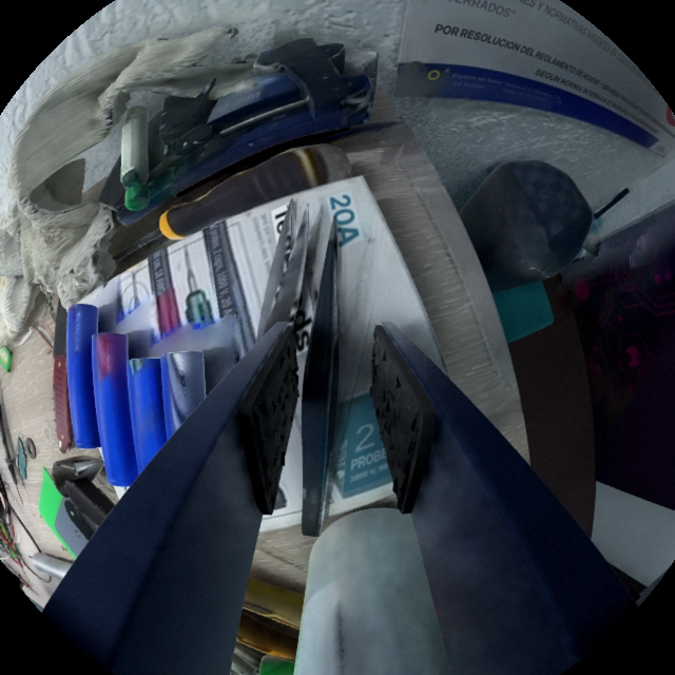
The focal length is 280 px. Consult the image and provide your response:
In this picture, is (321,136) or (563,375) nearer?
(321,136)

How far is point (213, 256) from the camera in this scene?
107 millimetres

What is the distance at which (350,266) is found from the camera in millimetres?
107

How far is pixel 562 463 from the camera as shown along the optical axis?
0.840 m

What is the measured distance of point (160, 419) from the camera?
0.087 metres

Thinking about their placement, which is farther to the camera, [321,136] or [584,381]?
[584,381]

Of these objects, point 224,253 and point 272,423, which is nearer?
point 272,423

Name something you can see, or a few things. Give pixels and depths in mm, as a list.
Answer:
- dark rounded container (526,239): 227 mm
- white cloth (68,266): 101 mm

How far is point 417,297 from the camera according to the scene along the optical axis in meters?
0.106

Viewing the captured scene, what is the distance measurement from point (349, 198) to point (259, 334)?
6.9 cm

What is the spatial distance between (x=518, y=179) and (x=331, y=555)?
393 mm

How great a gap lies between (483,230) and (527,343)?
813 mm

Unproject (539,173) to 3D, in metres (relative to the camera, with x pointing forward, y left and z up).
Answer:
(0.251, -0.263, 0.214)

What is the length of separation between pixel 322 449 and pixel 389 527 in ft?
0.167

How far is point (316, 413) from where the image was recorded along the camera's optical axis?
95mm

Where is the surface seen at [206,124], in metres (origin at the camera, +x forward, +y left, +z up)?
(0.103, 0.068, 0.110)

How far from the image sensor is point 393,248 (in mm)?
108

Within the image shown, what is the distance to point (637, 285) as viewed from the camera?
0.534 meters
